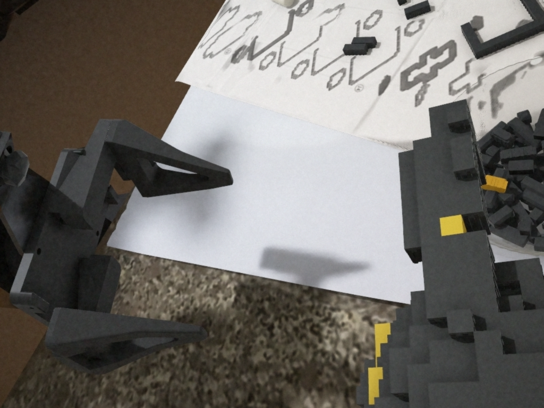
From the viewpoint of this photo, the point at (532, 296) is 17.5 cm away.
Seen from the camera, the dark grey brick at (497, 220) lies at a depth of 34.0 cm.
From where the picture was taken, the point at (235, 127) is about 53.1 cm away.
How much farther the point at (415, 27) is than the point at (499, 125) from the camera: 11.0 cm.
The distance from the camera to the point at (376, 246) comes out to 39.7 cm.
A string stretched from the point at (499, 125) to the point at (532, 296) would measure 23.1 cm.
